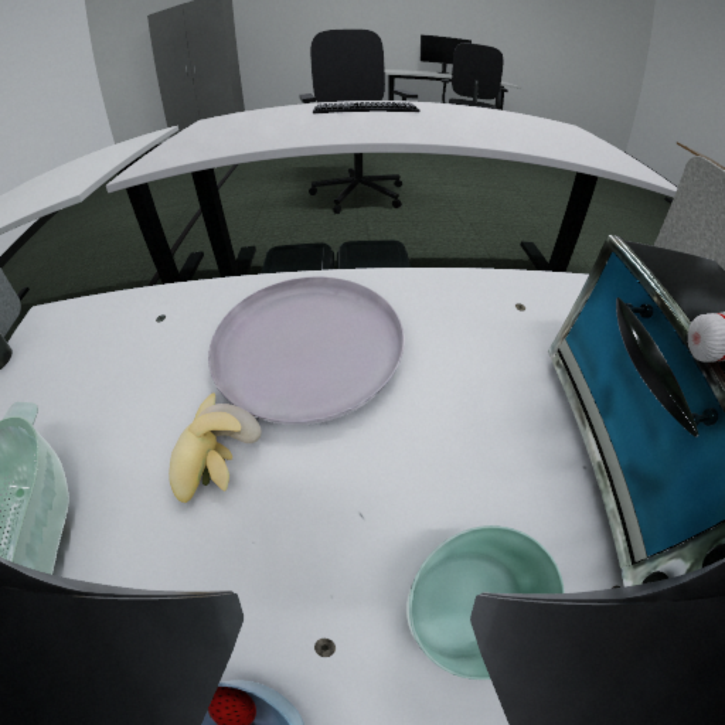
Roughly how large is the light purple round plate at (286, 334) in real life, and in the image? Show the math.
Actual size ~ 27.0 cm
Edges: (209, 350), (403, 350)
Apparent size = 403 - 209 = 194 px
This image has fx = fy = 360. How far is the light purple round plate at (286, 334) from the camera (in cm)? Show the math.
Distance from the camera = focal length * actual size / apparent size = 360 * 27.0 / 194 = 50.1 cm
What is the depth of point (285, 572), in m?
0.299
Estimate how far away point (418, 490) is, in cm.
35.6
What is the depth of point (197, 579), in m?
0.287
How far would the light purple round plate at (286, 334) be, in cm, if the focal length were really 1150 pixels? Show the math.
Distance from the camera = focal length * actual size / apparent size = 1150 * 27.0 / 194 = 160.1 cm
